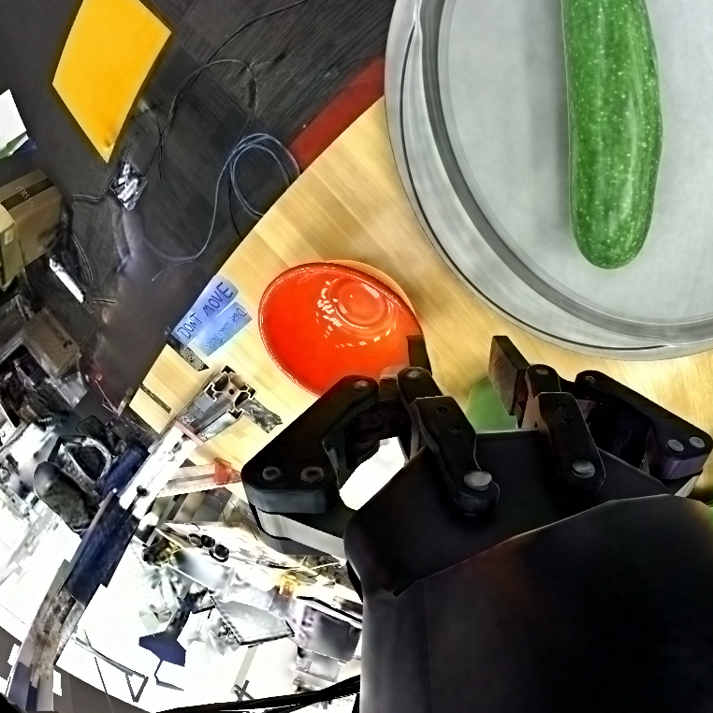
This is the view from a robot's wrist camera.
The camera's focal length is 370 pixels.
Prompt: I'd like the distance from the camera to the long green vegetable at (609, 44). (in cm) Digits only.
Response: 8.2

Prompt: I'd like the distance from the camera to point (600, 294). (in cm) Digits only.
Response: 19.5

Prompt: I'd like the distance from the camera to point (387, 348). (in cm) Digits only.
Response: 26.5

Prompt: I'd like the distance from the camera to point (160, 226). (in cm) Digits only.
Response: 126.3

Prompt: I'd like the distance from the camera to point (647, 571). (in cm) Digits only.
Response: 2.6

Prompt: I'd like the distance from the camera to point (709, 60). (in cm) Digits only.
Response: 7.9

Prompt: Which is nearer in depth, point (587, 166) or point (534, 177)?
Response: point (587, 166)

